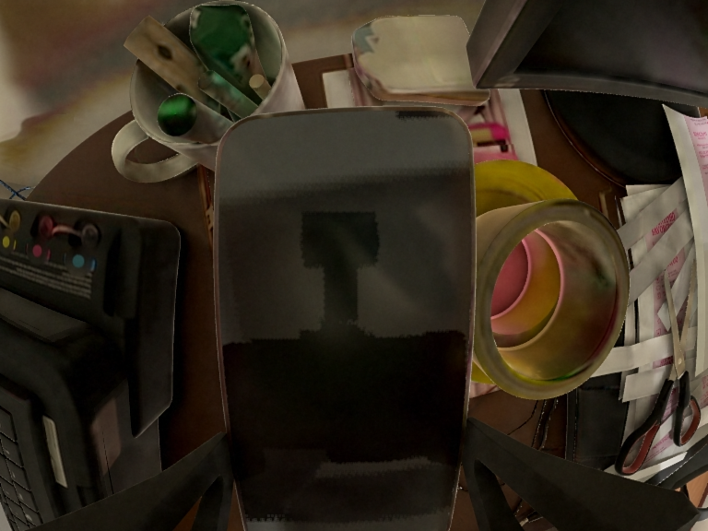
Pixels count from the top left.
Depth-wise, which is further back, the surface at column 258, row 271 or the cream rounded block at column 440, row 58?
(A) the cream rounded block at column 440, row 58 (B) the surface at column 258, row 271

A

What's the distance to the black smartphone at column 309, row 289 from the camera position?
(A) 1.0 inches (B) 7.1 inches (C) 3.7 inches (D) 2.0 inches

C

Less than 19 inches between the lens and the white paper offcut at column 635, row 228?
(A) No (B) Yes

B

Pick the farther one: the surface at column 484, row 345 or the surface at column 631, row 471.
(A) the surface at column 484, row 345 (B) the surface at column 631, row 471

B

